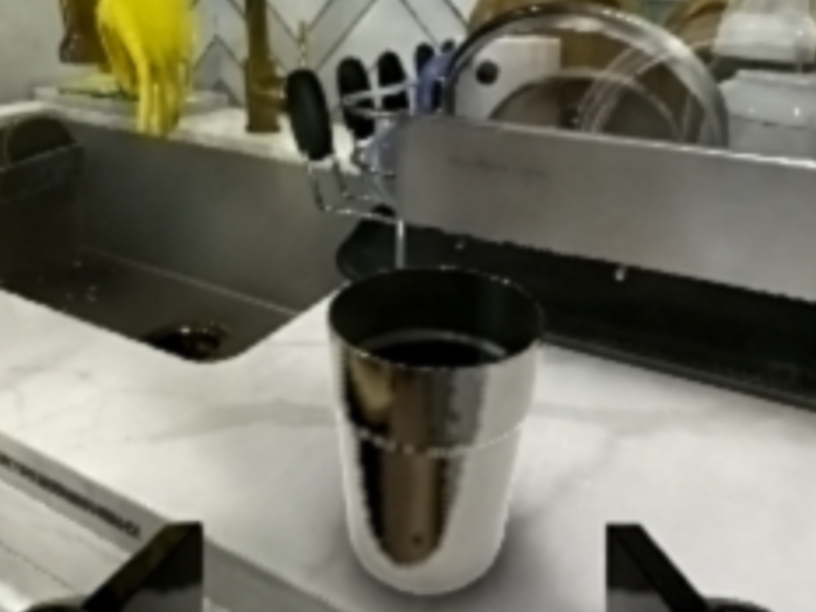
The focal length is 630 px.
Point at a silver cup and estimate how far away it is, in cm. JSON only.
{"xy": [408, 393], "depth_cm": 17.5}
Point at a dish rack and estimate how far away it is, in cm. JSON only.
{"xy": [684, 302], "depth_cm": 41.4}
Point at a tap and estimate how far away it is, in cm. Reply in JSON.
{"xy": [264, 75], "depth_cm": 81.5}
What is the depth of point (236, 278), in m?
0.897
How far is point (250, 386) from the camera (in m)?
0.325
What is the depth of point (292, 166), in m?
0.790
